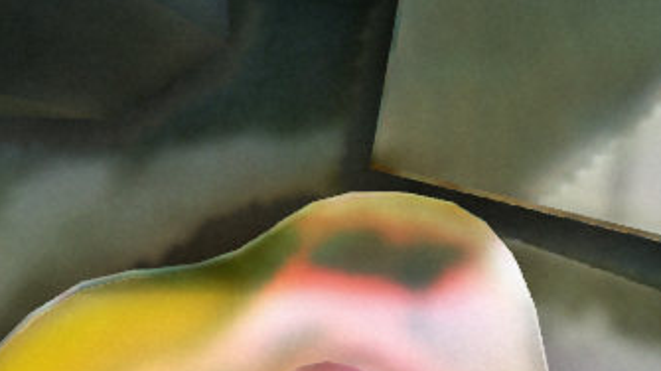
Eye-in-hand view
> Determine whether the surface at column 407, row 105 is positioned at a distance of less than 20 centimeters from the camera. (Y/N)
Y
> Has the surface at column 431, row 322 got more than 5 centimeters of space between it and the camera? (Y/N)
Y
> distance camera the surface at column 206, row 198
Measure in centimeters.
10.5
> Give me the direct distance from the surface at column 573, row 174 to the surface at column 431, row 322. Measure in centimeters.
3.5
